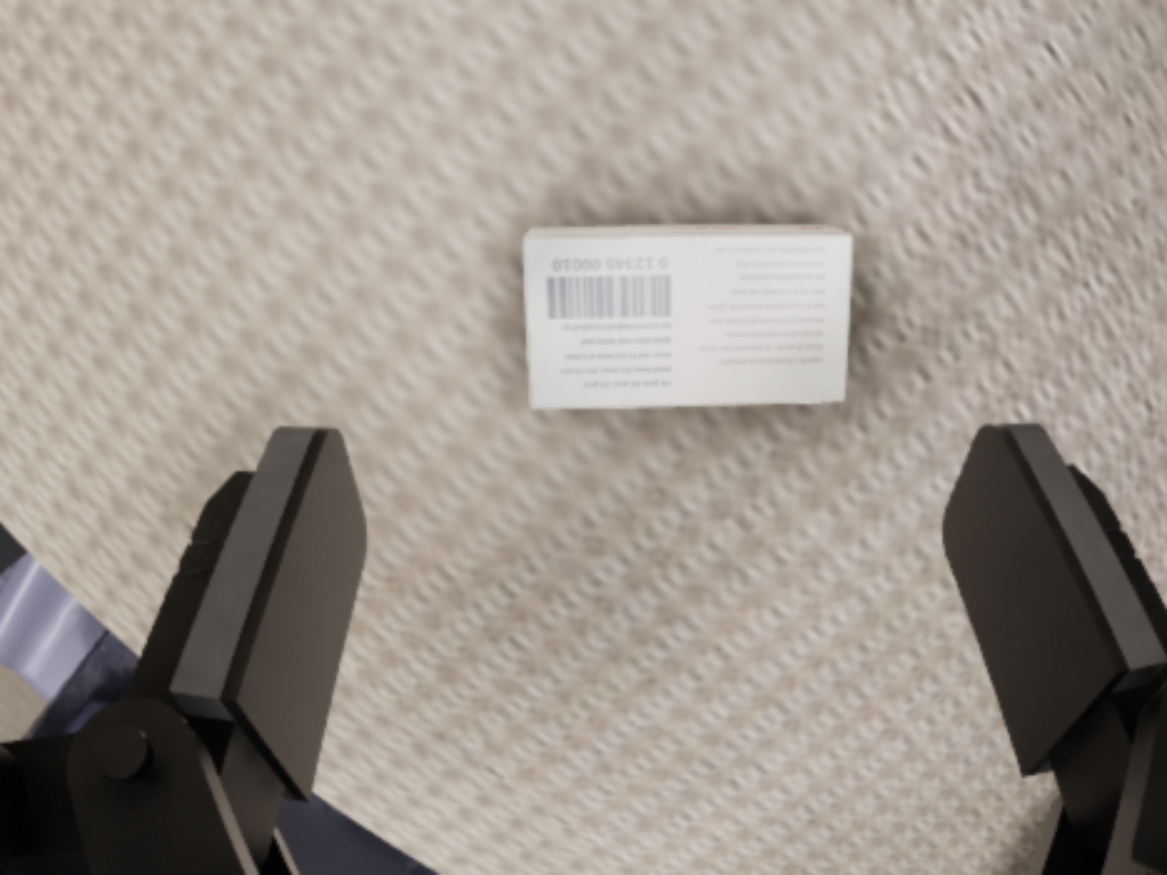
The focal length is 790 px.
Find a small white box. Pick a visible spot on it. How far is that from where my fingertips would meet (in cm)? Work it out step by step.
Where the fingertips would meet: pixel (666, 468), depth ≈ 9.5 cm
Small white box: pixel (716, 295), depth ≈ 13.1 cm
Ahead = object depth - fingertip depth = 13.1 - 9.5 = 3.6 cm
Right of the fingertips ≈ 1.2 cm
Down from the fingertips ≈ -2.4 cm
Distance = √(ahead² + right² + down²) = √(3.6² + 1.2² + (-2.4)²) = 4.5 cm
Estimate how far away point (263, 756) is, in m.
0.063
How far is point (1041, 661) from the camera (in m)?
0.070
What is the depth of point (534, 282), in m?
0.130
